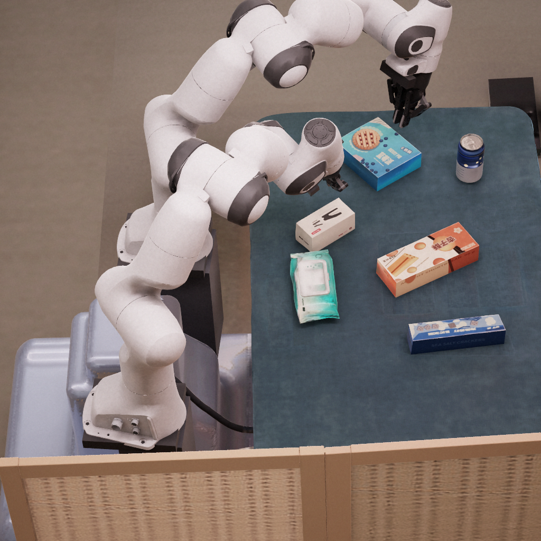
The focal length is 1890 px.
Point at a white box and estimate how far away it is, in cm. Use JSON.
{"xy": [310, 234], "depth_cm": 438.3}
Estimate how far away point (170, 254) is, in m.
3.712
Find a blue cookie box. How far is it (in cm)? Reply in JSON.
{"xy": [383, 150], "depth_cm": 456.5}
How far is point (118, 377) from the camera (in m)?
4.044
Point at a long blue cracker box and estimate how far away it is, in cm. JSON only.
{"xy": [487, 335], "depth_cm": 418.6}
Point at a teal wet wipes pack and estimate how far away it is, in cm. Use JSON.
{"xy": [321, 294], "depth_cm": 427.3}
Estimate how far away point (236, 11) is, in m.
4.050
